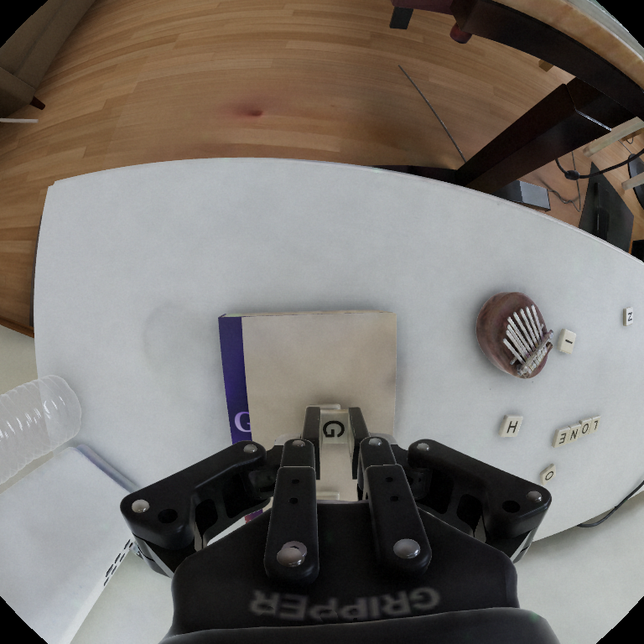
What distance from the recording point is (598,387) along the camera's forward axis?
20.1 centimetres

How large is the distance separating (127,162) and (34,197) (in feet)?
1.954

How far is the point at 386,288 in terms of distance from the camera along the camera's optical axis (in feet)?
0.626

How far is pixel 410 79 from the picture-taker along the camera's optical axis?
2.380ft

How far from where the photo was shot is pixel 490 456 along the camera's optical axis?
0.205 metres

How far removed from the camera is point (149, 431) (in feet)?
0.662

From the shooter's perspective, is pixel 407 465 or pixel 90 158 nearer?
pixel 407 465

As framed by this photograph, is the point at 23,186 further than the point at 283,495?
Yes

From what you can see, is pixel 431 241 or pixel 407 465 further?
pixel 431 241

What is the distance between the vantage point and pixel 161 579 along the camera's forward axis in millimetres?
191

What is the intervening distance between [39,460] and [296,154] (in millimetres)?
954

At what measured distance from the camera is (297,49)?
2.355 ft

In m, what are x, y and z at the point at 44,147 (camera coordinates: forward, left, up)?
(0.731, 1.303, 0.820)

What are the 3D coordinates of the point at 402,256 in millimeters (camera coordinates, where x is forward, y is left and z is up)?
(189, -55, 45)

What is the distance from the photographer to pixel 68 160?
0.747 metres

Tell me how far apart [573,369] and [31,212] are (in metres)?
1.715

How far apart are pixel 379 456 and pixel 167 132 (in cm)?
110.1
